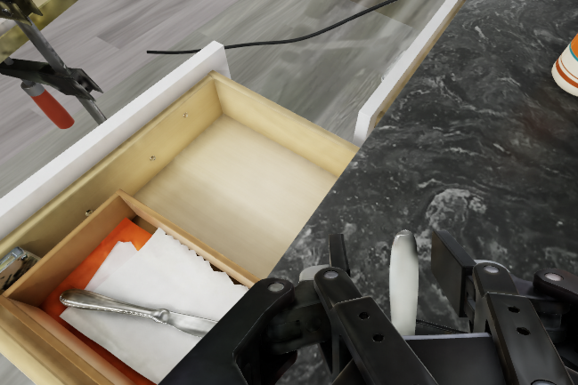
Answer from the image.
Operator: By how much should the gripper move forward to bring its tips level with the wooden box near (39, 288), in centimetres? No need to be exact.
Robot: 19
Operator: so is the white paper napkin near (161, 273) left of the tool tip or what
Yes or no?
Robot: Yes.
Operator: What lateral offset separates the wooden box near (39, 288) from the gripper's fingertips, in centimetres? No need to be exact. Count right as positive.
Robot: -34
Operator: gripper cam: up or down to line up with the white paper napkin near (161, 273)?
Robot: down
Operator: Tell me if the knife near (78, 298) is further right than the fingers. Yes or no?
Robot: No.
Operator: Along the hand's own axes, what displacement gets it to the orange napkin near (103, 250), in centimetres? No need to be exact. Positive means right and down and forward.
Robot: -30, +11, +25
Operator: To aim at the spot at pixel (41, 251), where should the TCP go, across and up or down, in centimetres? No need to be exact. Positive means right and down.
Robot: -35, +10
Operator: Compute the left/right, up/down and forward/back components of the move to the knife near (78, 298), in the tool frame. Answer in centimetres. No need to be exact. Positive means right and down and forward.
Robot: -30, +15, +20
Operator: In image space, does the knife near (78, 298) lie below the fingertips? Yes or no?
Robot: Yes.
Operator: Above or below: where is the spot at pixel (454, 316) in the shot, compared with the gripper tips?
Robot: Below.
